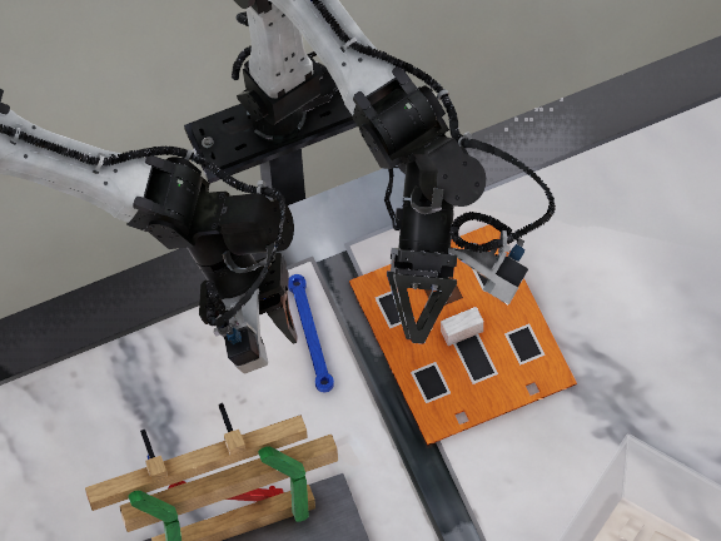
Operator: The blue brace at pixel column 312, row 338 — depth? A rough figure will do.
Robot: Looks like 451 centimetres.
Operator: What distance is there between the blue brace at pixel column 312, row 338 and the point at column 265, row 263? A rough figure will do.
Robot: My estimate is 30 centimetres.
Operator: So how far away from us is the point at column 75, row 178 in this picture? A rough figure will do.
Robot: The camera is 418 centimetres from the point at column 75, row 178.
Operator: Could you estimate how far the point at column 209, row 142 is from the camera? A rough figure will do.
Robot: Approximately 461 centimetres.
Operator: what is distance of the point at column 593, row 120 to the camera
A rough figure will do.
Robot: Looks like 464 centimetres.
